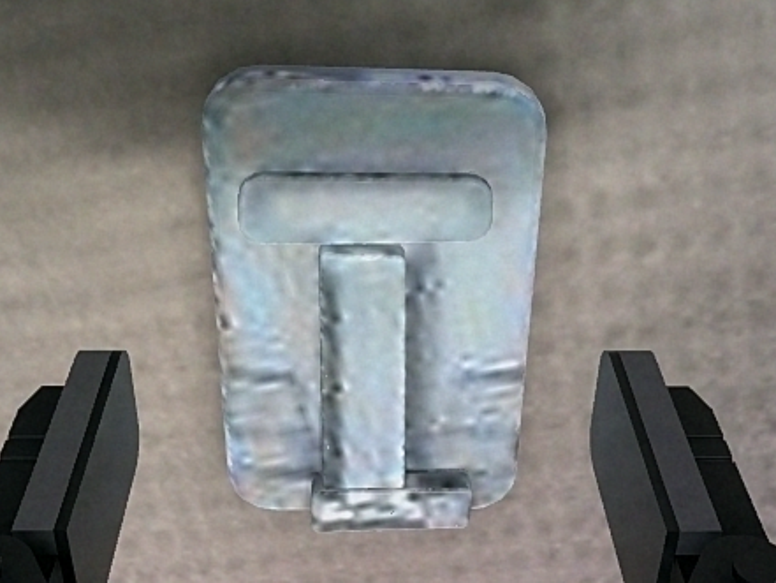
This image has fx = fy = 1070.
[request] At what distance from the camera does the light grey rectangular slab appear in m? Tell me briefly.
[reply] The camera is 0.207 meters from the light grey rectangular slab.
[request] What's the actual width across the light grey rectangular slab in m? Tell me briefly.
[reply] It measures about 0.066 meters.
